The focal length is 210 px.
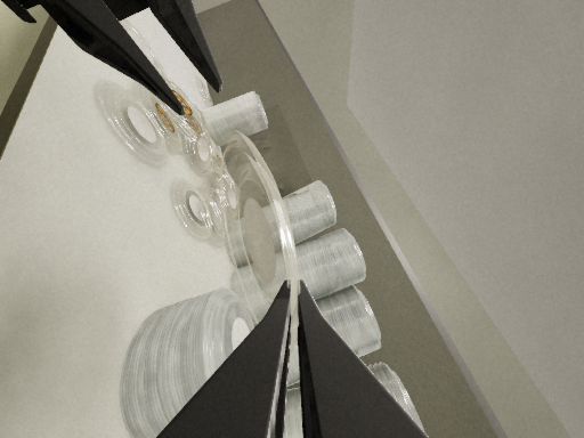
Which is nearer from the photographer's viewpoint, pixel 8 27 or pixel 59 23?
pixel 59 23

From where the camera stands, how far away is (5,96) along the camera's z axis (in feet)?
1.004

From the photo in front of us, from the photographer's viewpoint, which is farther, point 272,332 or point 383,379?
point 383,379

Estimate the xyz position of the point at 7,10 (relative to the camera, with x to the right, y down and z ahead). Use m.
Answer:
(-0.490, -0.358, 0.354)

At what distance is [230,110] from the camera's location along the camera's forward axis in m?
0.834

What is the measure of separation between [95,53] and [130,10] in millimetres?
42

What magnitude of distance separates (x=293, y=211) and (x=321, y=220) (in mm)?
87

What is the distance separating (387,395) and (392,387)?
0.526 metres

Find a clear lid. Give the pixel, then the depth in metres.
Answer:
[143, 143], 0.368 metres

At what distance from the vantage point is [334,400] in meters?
0.041

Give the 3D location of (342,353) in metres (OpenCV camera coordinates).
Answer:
(0.013, 0.035, 0.053)

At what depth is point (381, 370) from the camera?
1.514ft

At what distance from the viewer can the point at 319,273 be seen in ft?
1.674

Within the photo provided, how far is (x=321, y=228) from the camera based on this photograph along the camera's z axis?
0.636m

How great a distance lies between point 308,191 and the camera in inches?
24.52

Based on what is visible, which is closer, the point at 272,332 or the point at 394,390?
the point at 272,332

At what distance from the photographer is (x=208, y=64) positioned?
12.4 centimetres

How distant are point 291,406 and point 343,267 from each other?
0.322 m
